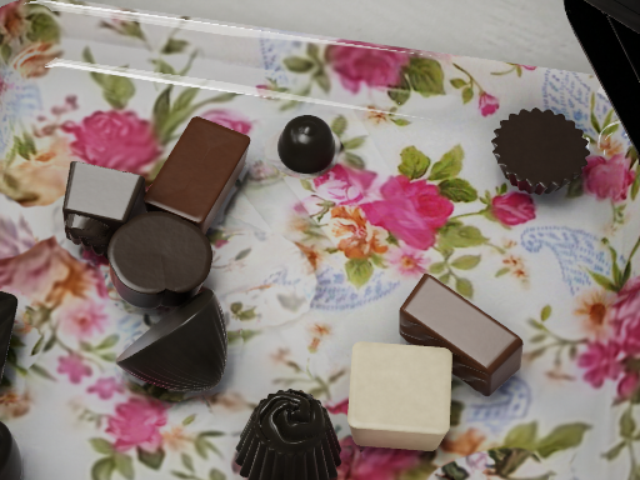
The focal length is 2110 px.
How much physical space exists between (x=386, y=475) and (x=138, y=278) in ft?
0.29

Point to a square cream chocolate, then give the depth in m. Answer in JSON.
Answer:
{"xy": [391, 385], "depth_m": 0.573}

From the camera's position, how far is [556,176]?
619 mm

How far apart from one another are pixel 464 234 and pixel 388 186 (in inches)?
1.08

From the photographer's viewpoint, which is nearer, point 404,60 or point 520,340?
point 520,340

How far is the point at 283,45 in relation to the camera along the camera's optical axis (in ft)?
2.12

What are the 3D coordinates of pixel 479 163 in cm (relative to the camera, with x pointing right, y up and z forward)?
(4.8, 2.3, 63.7)

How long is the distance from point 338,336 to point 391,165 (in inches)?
2.49

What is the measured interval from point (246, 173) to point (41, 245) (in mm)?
65

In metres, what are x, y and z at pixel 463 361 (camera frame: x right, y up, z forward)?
(0.039, -0.034, 0.581)

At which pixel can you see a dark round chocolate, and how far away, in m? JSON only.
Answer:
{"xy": [314, 449], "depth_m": 0.558}

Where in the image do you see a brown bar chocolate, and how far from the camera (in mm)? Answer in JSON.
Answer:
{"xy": [489, 354], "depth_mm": 577}

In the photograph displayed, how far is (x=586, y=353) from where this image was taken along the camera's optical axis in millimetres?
601

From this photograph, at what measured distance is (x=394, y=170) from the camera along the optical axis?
63.4cm

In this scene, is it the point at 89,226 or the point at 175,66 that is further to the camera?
the point at 175,66

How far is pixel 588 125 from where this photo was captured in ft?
2.11

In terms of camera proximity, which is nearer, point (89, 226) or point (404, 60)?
point (89, 226)

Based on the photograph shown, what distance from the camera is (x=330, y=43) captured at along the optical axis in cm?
64.5

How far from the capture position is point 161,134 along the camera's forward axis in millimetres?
636

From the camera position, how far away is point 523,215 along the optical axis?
2.058 feet
